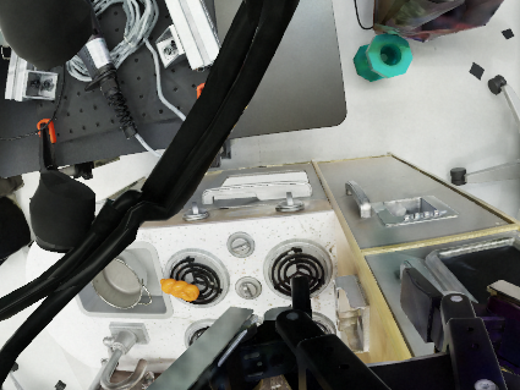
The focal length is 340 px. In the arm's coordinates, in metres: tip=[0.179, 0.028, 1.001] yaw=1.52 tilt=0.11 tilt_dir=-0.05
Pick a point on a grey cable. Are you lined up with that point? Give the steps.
Grey cable: at (121, 49)
Spot straight below the gripper: (294, 127)
Error right in the picture ≈ -0.245 m
Error up in the picture ≈ 0.175 m
Picture right, in the arm's axes = (cos(yaw), sin(yaw)) = (cos(1.52), sin(1.52)) = (0.051, 0.999)
Picture up, in the arm's axes = (-sin(yaw), cos(yaw)) = (-0.999, 0.051)
Move = error right × picture right + error up × picture up = -0.245 × (0.051, 0.999) + 0.175 × (-0.999, 0.051) = (-0.187, -0.236) m
Target = tip + move = (0.179, 0.028) + (-0.187, -0.236) = (-0.008, -0.208) m
Distance to move = √((-0.187)² + (-0.236)²) = 0.301 m
Lined up (within 0.02 m)? 0.301 ≥ 0.02, so no
